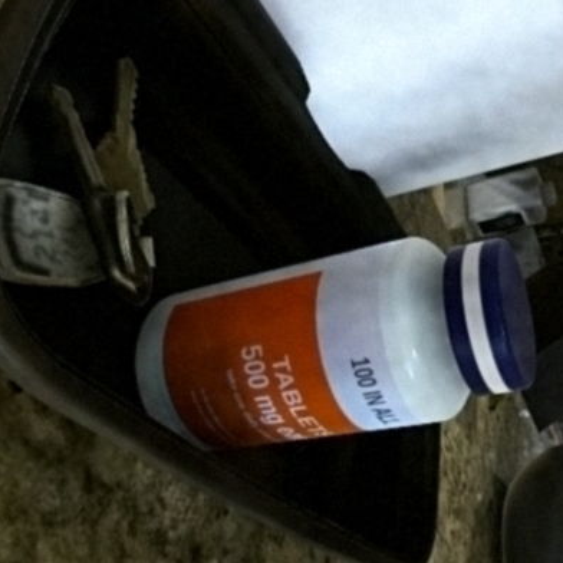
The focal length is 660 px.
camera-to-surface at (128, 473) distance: 19 cm.
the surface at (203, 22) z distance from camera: 22 cm.
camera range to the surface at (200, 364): 18 cm.
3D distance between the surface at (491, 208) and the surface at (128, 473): 94 cm.
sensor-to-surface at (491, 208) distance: 103 cm.
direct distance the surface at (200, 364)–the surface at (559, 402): 69 cm.
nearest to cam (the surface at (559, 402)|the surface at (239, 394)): The surface at (239, 394).
